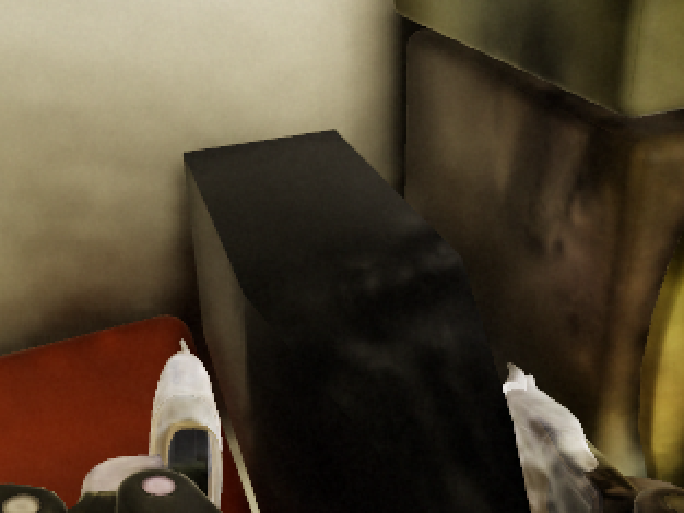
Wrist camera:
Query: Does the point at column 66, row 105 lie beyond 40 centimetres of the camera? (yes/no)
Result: No.
